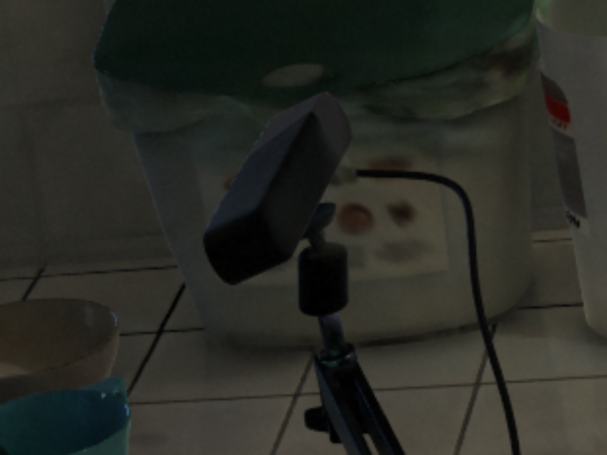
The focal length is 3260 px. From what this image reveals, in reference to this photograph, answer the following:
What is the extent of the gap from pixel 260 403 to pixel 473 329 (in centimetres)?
15.1

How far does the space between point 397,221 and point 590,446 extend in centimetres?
21.5

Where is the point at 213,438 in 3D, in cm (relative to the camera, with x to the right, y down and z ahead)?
(-5.4, 12.7, 196.9)

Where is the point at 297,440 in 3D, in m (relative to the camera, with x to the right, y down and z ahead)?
(-0.003, 0.127, 1.948)

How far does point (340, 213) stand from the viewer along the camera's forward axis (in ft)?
6.614

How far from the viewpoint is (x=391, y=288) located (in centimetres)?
203.9

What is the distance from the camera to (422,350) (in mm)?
2046

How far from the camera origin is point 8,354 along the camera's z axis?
2058mm

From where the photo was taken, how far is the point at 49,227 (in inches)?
89.78

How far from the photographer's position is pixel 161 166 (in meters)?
2.049

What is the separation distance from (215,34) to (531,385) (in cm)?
29.2

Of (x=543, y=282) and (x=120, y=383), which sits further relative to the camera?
(x=543, y=282)

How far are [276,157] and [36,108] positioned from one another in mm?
697

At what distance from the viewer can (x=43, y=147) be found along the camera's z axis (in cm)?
225.8

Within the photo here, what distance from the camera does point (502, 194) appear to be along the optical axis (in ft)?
6.646

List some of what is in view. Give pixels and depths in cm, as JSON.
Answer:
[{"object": "green bin liner", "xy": [455, 94], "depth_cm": 197.2}, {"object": "blue cup", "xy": [80, 454], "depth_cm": 182.1}]

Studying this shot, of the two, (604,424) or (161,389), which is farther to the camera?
(161,389)

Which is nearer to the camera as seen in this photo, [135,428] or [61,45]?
[135,428]
